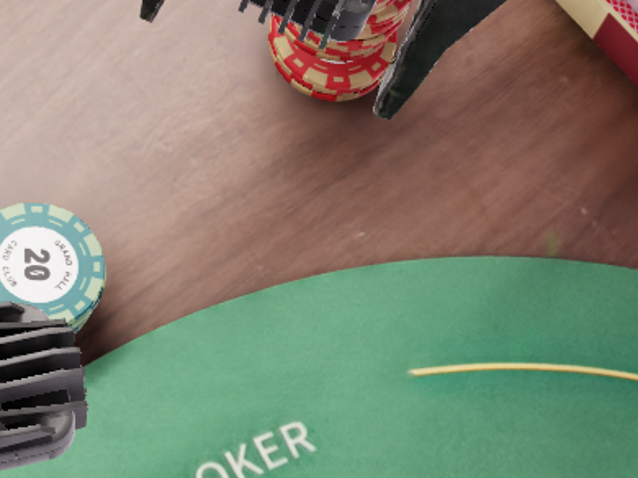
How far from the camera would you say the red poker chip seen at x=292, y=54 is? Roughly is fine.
about 102 centimetres
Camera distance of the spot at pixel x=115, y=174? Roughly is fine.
about 101 centimetres
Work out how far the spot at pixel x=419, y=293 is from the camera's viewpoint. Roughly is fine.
about 101 centimetres
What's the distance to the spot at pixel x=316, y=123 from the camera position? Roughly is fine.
about 103 centimetres
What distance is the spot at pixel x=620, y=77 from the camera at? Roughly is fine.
about 106 centimetres
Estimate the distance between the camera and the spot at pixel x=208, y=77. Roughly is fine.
about 103 centimetres
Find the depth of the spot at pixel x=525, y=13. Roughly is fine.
about 106 centimetres
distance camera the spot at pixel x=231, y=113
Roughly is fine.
about 102 centimetres
